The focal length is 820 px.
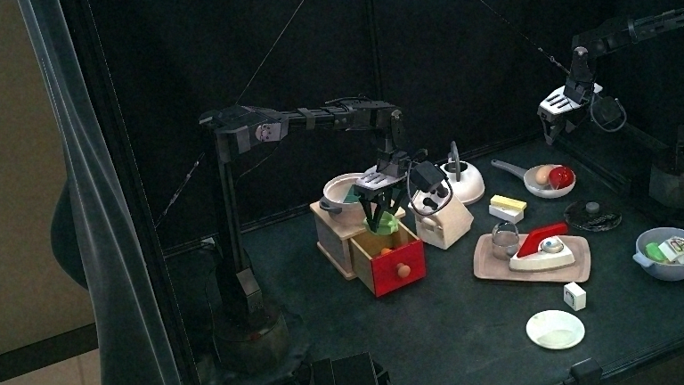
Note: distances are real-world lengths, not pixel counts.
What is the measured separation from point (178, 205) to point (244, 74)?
0.32 meters

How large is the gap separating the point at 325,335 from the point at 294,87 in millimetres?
547

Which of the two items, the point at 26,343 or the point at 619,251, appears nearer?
the point at 619,251

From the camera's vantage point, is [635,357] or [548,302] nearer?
[635,357]

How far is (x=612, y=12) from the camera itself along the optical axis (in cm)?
196.4

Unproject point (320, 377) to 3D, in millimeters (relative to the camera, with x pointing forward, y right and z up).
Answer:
(847, -23, -191)

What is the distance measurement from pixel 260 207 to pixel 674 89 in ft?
3.20

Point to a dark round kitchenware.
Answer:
(606, 215)

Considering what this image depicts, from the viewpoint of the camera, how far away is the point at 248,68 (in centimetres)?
169.8

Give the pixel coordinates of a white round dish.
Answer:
[554, 326]

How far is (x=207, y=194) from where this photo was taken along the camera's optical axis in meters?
1.79

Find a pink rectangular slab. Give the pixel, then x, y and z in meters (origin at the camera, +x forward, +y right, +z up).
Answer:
(582, 269), at (1.579, 0.464, -0.148)

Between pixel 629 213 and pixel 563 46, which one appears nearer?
pixel 629 213

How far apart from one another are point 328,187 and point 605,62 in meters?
0.83

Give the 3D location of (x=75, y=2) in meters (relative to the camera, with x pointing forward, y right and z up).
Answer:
(0.770, -0.250, 0.178)

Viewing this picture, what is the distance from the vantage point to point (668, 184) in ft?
5.38

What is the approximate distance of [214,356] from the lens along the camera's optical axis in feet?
4.76

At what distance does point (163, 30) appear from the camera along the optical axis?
1596 millimetres

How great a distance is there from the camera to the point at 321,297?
1622mm

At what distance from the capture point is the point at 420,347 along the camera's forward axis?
4.812 feet
